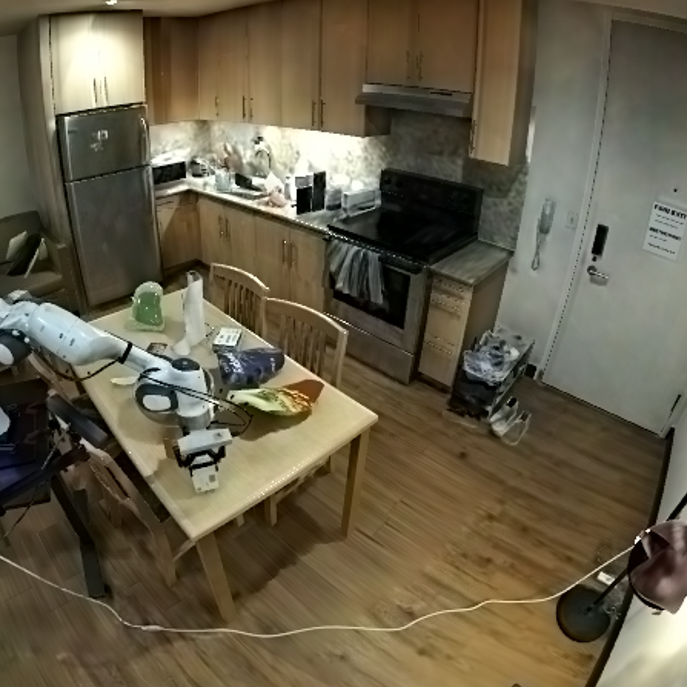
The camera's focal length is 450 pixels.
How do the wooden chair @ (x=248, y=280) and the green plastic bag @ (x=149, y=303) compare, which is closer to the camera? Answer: green plastic bag
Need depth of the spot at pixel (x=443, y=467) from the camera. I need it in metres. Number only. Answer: 2.34
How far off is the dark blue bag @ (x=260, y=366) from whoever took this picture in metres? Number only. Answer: 1.65
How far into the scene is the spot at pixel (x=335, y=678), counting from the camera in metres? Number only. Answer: 1.39
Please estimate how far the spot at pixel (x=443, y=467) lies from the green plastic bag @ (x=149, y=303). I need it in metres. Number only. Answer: 1.70
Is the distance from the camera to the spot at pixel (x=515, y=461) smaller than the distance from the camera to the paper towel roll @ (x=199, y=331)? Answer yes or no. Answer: no
